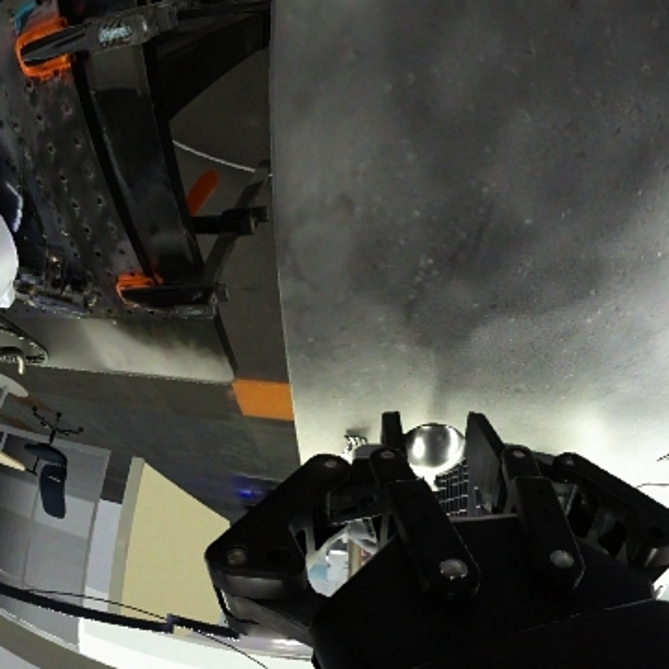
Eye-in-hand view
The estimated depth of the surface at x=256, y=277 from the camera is 159.5 cm.
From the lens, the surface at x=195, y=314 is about 28.2 cm away.
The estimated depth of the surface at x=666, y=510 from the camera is 7.2 cm.
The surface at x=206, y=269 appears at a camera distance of 30.6 cm.
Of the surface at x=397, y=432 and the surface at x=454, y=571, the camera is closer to the surface at x=454, y=571.
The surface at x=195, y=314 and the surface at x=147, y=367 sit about 21.6 cm from each other.
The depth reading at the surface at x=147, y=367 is 44.4 cm.
